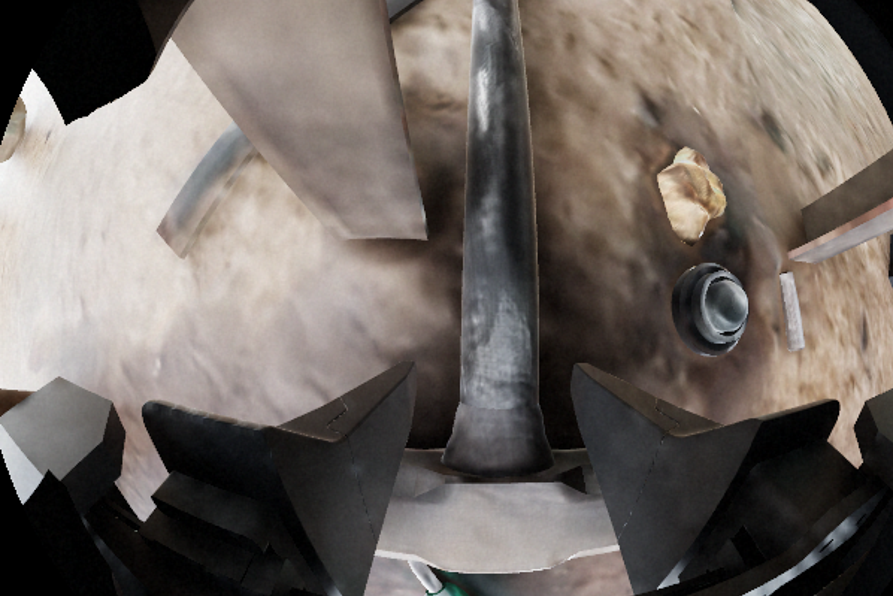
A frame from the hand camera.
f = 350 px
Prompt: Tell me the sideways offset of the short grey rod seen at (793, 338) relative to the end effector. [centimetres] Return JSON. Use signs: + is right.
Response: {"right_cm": 16.5}

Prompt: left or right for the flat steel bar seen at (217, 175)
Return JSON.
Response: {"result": "left"}

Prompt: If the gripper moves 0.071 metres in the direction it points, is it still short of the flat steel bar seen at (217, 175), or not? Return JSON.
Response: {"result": false}

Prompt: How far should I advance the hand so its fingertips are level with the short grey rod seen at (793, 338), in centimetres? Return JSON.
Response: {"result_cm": 2.0}

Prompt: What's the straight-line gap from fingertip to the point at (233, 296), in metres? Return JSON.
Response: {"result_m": 0.126}

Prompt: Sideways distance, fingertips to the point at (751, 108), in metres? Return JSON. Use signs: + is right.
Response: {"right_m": 0.198}

